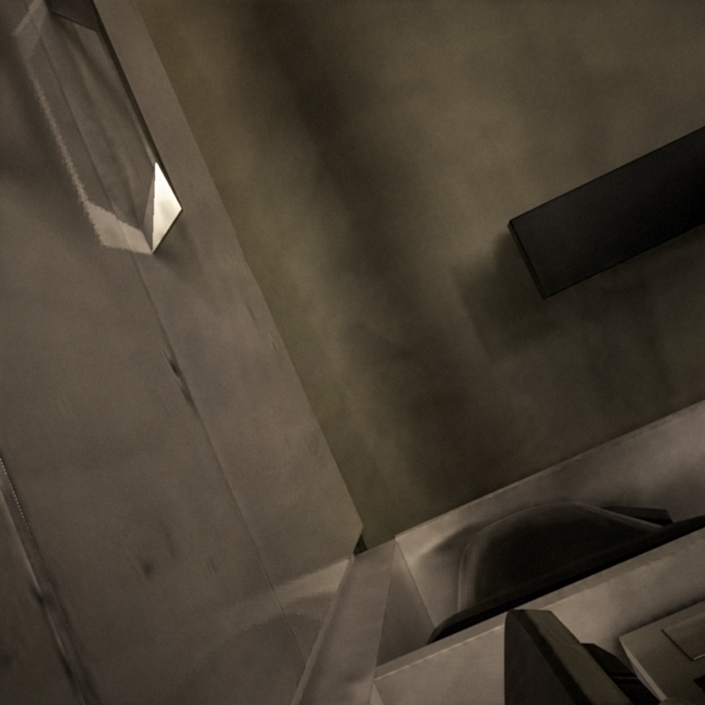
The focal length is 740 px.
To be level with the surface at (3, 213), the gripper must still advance 0.13 m.
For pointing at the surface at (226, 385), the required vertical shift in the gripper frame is up.
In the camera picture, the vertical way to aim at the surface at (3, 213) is up.
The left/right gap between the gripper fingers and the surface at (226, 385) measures 0.06 m to the left.
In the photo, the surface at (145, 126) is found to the left of the gripper.
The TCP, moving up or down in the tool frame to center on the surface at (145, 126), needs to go 0.19 m up.
